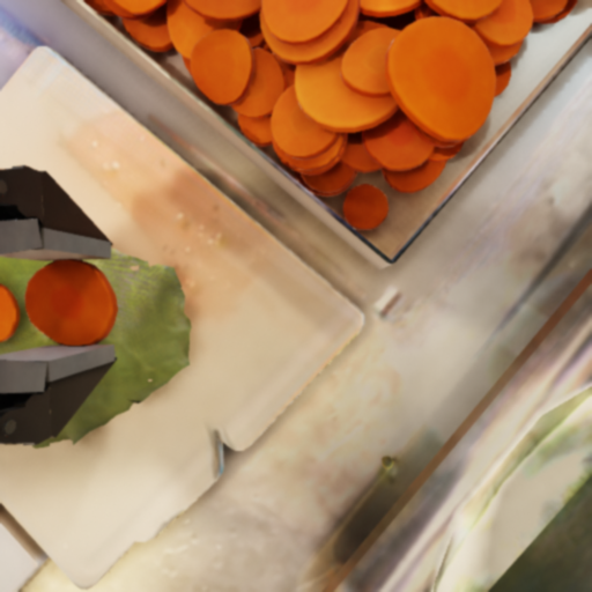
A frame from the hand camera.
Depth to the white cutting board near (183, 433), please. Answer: 20.8 cm.
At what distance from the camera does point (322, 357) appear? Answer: 20.0 cm.
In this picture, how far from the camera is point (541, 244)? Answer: 19.6 cm.
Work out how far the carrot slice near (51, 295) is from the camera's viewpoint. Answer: 15.6 cm.
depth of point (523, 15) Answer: 17.3 cm.
